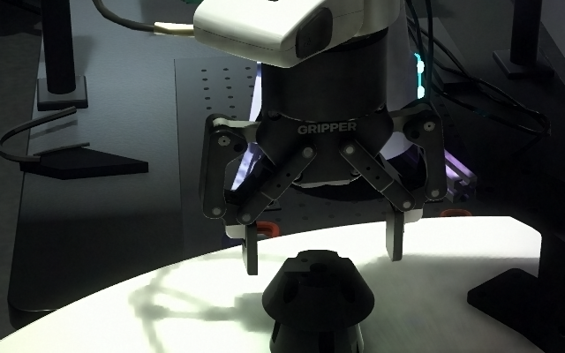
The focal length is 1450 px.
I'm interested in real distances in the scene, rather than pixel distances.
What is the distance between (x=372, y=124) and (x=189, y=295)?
0.222m

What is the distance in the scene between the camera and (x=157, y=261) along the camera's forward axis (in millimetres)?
1329

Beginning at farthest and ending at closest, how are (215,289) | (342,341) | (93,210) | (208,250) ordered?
(93,210)
(208,250)
(215,289)
(342,341)

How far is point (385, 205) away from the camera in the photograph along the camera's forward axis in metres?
1.392

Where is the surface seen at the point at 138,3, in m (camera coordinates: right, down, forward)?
(-0.189, -0.227, 1.894)

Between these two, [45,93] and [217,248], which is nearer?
[217,248]

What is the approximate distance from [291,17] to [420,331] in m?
0.297

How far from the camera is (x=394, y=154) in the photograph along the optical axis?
4.556 ft

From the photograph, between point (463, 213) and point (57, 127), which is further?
point (57, 127)

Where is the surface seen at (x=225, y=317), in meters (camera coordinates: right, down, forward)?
(-0.039, 0.096, 0.992)

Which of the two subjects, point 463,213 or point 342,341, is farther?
point 463,213

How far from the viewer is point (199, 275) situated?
3.407 ft

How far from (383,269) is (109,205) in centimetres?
44.9

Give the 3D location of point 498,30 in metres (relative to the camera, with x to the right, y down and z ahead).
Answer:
(0.270, -0.183, 1.813)

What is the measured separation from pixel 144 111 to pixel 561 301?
2.536ft

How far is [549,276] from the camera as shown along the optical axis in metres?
0.932

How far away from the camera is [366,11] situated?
0.800 meters

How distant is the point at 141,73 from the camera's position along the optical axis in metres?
1.697

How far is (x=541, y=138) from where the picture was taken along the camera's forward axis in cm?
149.9

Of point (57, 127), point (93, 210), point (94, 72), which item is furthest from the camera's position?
point (94, 72)

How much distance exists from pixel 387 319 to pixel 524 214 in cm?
12.4

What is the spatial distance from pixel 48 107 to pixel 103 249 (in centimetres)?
31.0

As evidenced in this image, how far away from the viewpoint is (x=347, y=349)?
937 mm
